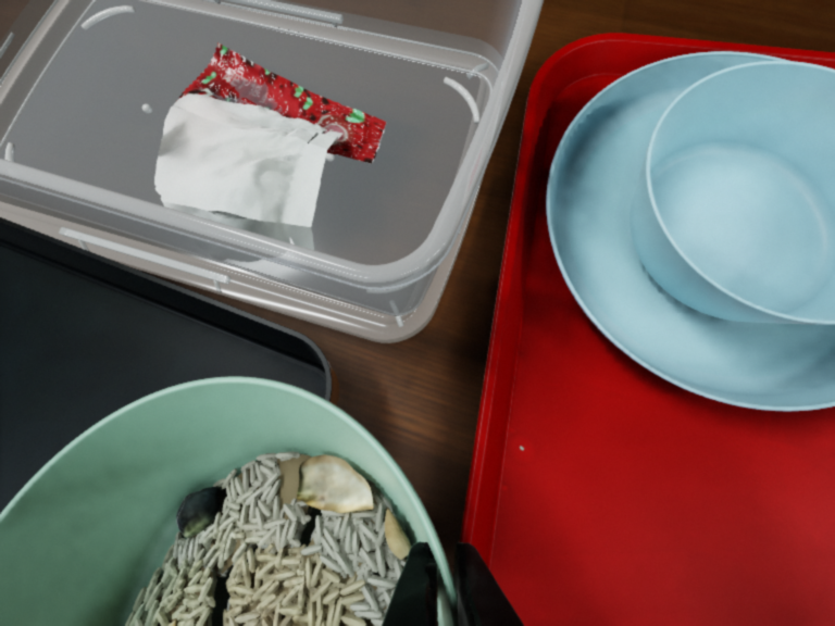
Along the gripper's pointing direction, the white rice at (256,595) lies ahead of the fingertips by 2 cm.
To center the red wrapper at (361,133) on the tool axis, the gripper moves 4 cm to the left and 11 cm up.
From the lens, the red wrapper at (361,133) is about 23 cm away.
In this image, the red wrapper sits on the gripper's left.
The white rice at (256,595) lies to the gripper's left.
